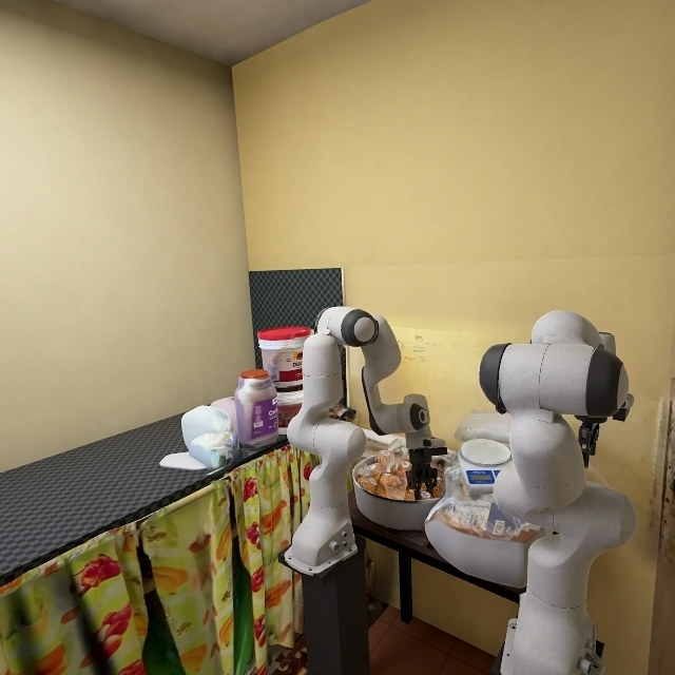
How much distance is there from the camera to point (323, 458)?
122.0cm

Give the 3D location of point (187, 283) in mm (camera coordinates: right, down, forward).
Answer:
(-692, -250, 2016)

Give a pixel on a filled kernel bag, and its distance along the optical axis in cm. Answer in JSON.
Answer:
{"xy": [368, 468], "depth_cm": 157.1}

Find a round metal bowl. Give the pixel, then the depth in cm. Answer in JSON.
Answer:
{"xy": [394, 519], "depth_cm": 138.0}

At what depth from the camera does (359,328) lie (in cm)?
115.4

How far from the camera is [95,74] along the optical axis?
65.20 inches

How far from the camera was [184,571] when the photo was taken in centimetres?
133.5

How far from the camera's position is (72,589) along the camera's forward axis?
3.629ft

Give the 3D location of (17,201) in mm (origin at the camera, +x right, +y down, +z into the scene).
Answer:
(-1094, -463, 1496)

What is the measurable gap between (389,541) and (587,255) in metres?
1.110

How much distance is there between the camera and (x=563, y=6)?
1.289 m

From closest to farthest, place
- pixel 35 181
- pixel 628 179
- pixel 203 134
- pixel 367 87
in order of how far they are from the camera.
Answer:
pixel 628 179 < pixel 35 181 < pixel 367 87 < pixel 203 134

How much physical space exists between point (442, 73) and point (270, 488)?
5.331 feet

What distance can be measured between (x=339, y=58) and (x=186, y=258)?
1060 mm

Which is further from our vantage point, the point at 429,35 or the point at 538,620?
the point at 429,35

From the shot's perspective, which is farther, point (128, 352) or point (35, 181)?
point (128, 352)

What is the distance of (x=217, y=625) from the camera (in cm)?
145.0

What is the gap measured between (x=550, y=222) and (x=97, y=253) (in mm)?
1647

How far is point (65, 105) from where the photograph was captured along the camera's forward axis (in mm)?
1588
